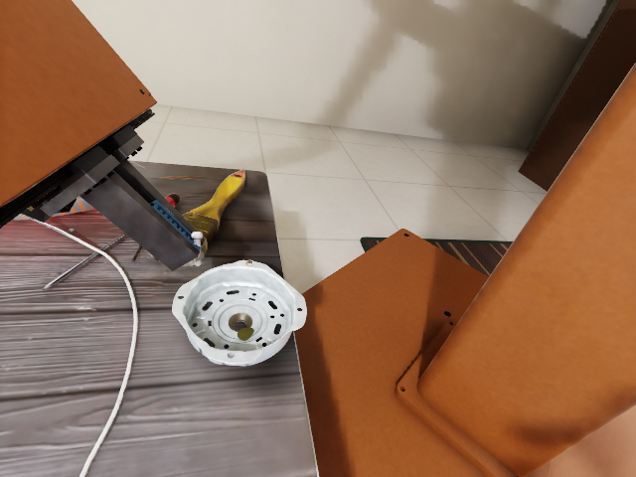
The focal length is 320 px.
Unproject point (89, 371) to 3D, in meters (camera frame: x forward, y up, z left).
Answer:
(0.221, -0.090, 0.155)

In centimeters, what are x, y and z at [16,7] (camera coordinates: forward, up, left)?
(16.2, 11.6, 15.1)

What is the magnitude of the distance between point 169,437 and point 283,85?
1989 mm

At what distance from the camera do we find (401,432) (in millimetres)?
377

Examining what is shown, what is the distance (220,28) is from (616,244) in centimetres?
194.9

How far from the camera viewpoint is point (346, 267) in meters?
0.60

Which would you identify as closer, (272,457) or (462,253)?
(272,457)

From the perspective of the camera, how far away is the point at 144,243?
0.21m

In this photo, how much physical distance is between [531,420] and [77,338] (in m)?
0.41

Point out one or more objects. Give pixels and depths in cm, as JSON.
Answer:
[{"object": "grey motor end cover", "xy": [194, 292], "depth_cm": 26.4}, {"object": "thin white wire", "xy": [133, 340], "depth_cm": 24.0}]

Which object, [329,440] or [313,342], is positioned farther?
[313,342]

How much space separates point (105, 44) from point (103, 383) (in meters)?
0.23

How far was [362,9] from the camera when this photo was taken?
5.725ft

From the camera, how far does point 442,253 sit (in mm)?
690

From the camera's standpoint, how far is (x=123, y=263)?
30.2 centimetres

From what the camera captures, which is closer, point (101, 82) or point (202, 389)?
point (101, 82)

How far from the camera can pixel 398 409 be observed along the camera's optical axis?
39.9 cm

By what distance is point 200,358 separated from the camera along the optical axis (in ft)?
0.80
